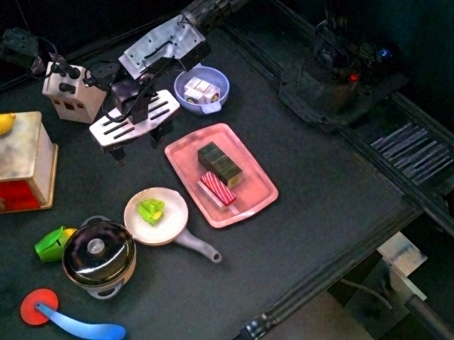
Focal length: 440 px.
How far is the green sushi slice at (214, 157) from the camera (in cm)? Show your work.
True size ≈ 5.0 cm
Edges: (205, 169), (221, 150)
Size in the image = √((221 - 205)² + (169 - 150)²) = 25 px
Distance from the camera = focal length · true size / size in the image = 440 · 5.0 / 25 = 88.0 cm
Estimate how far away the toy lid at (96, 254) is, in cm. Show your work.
True size ≈ 11.5 cm
Edges: (72, 280), (124, 227)
Size in the image = √((124 - 72)² + (280 - 227)²) = 74 px
Distance from the camera = focal length · true size / size in the image = 440 · 11.5 / 74 = 68.4 cm
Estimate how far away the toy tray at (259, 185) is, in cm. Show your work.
True size ≈ 15.3 cm
Edges: (189, 194), (250, 153)
Size in the image = √((250 - 189)² + (194 - 153)²) = 73 px
Distance from the camera = focal length · true size / size in the image = 440 · 15.3 / 73 = 92.2 cm
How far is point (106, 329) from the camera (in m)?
0.698
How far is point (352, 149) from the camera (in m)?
0.934
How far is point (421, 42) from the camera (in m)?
0.975
